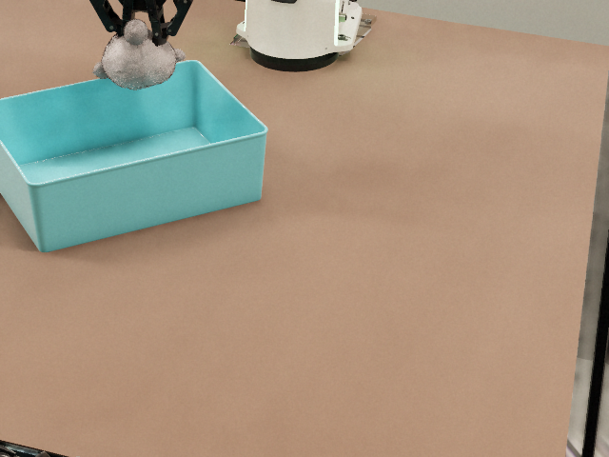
Seen from the camera, the grey plush toy near (121,65) lies at a depth of 2.07 meters.
The z-distance from the camera to point (108,112) is 2.20 meters.
The distance between the lens and point (568,404) is 1.73 meters.
From the camera's viewpoint, the closer of point (538,100) and point (88,358) is point (88,358).
The camera is separated from point (276,199) by 2.10 meters.
